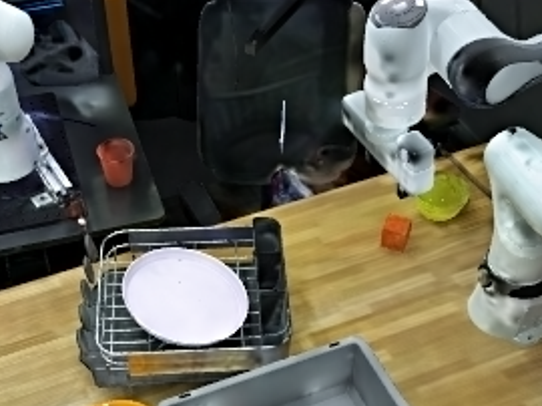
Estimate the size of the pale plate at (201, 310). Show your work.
Real size ≈ 24.2 cm
Edges: (122, 296), (246, 296)
Size in the image = 246 − 122 = 124 px
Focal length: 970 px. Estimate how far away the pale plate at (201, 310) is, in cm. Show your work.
Distance from the camera = focal length × real size ÷ size in the image = 970 × 24.2 ÷ 124 = 189.3 cm
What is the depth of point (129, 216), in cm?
206.1
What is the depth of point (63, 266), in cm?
287.3
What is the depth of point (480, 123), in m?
2.516
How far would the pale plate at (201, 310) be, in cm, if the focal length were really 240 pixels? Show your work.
Distance from the camera = focal length × real size ÷ size in the image = 240 × 24.2 ÷ 124 = 46.8 cm
